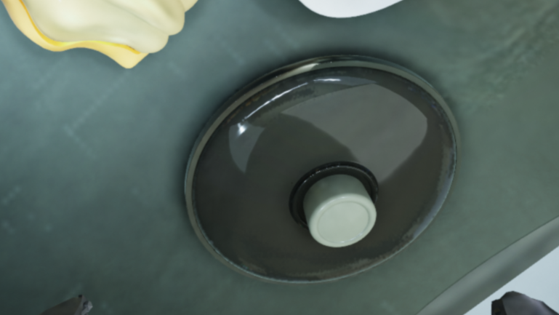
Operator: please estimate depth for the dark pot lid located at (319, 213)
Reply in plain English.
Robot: From the viewpoint of this photo, the dark pot lid located at (319, 213) is 0.245 meters away.
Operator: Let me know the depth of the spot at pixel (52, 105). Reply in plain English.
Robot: From the viewpoint of this photo, the spot at pixel (52, 105) is 0.233 meters away.
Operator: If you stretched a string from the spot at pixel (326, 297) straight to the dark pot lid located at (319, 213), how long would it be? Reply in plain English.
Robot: The distance separating the spot at pixel (326, 297) and the dark pot lid located at (319, 213) is roughly 0.088 meters.
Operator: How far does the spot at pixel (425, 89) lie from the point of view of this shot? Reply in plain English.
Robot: From the look of it, the spot at pixel (425, 89) is 0.248 meters from the camera.
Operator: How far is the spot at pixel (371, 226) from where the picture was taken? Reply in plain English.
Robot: Measured from the camera, the spot at pixel (371, 226) is 0.254 meters away.
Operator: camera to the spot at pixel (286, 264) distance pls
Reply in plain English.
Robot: From where the picture was taken, the spot at pixel (286, 264) is about 0.280 meters away.
